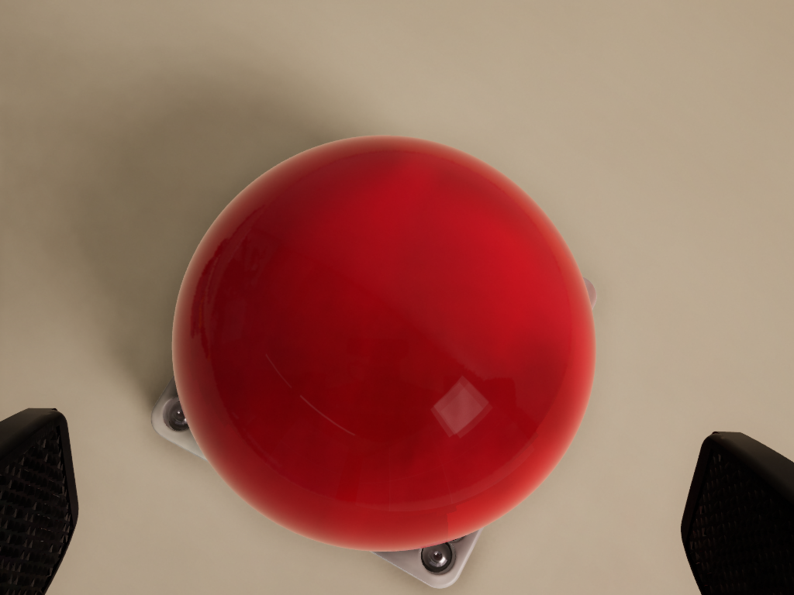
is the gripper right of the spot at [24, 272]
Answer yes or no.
yes
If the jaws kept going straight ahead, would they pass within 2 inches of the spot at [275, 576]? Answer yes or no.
no
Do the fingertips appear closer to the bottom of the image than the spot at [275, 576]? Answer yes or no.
no
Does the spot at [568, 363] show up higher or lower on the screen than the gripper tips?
higher
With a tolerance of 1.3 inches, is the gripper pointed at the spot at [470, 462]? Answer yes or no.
yes
